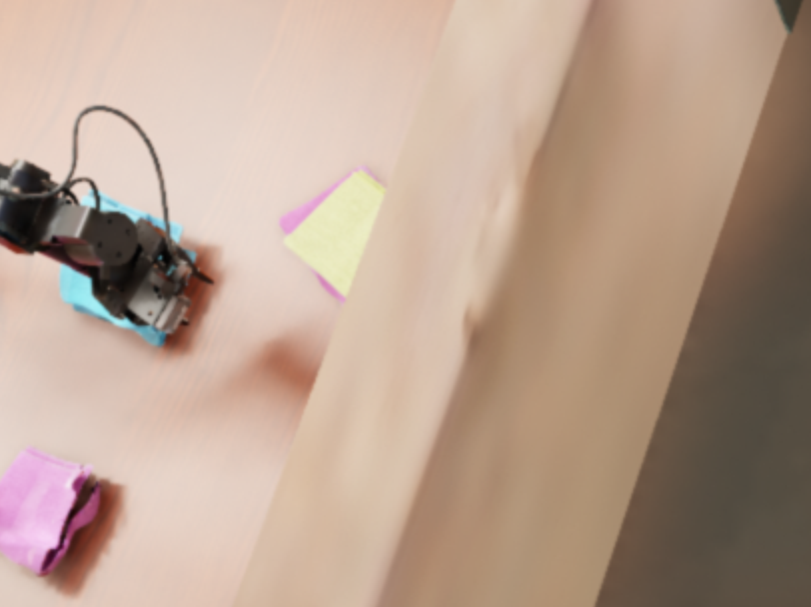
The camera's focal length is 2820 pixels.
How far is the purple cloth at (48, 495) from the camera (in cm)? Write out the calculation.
Real size ≈ 12.7 cm
Edge pixels: (6, 555), (72, 463)
Size in pixels = √((72 − 6)² + (555 − 463)²) = 113 px
Depth = focal length × real size / size in pixels = 2820 × 12.7 / 113 = 316.9 cm
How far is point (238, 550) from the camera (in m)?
3.104
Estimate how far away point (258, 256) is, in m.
3.217
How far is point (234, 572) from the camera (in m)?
3.097
